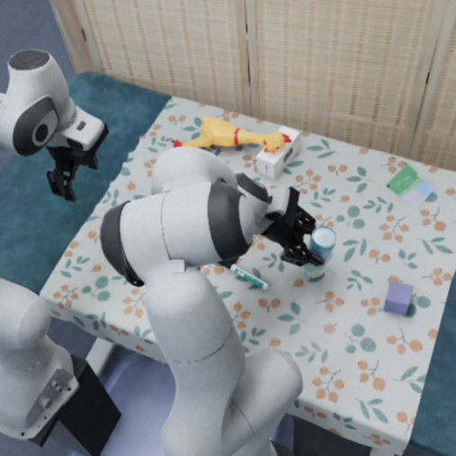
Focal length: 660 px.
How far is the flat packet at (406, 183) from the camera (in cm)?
175.4
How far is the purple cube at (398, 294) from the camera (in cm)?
154.0
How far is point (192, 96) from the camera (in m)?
2.048
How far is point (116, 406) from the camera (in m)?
1.779
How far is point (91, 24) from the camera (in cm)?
190.4
